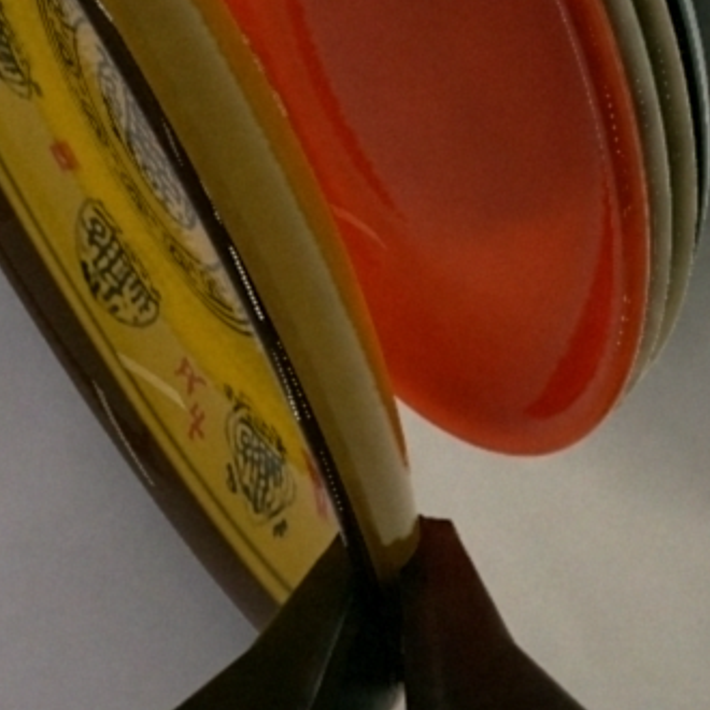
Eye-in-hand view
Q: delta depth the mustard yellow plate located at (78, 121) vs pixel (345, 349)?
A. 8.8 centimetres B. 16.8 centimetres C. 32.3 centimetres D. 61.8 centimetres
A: A. 8.8 centimetres
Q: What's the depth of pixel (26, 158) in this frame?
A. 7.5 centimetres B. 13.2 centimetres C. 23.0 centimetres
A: C. 23.0 centimetres
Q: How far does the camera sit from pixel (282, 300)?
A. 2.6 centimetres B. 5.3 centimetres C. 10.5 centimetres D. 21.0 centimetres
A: C. 10.5 centimetres
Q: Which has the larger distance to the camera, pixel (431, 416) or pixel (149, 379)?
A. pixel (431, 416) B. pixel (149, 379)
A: A. pixel (431, 416)
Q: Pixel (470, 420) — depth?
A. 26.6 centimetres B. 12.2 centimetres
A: A. 26.6 centimetres
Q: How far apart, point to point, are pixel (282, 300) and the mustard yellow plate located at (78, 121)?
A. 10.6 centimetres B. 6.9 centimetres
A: A. 10.6 centimetres
